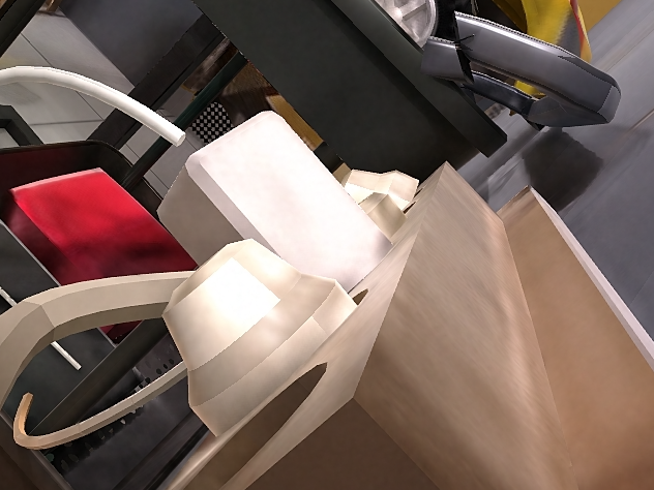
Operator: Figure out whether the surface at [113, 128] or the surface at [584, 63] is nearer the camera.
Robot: The surface at [584, 63] is closer.
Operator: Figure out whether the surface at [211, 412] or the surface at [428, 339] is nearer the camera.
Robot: The surface at [428, 339] is closer.
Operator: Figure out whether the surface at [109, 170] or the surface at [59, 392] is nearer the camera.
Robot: The surface at [59, 392] is closer.
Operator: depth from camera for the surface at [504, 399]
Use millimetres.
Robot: Somewhere near 119 mm.
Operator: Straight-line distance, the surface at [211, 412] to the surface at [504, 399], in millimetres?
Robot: I'd say 50 mm.
